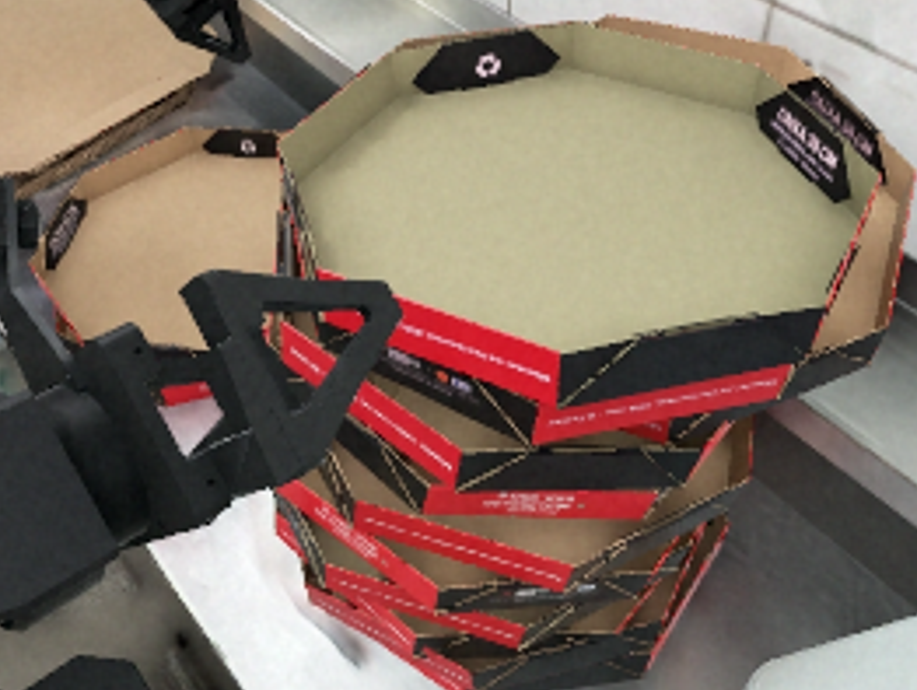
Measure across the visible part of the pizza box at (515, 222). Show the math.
Real size ≈ 36.2 cm
Opposite edges: (301, 258), (867, 164)
Size in the image = sqrt((867 - 301)^2 + (258 - 164)^2) = 574 px
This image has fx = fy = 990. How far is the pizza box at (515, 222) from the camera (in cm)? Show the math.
Depth = focal length * real size / size in the image = 990 * 36.2 / 574 = 62.4 cm
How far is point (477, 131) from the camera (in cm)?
72.5
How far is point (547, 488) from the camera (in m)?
0.599
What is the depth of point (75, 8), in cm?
151.8
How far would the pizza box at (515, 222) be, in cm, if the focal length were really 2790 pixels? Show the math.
Depth = focal length * real size / size in the image = 2790 * 36.2 / 574 = 176.0 cm
